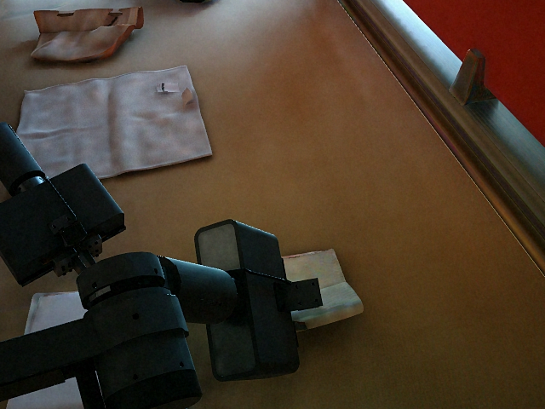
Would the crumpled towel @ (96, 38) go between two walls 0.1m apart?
No.

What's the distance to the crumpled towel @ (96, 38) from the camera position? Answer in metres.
1.29m.

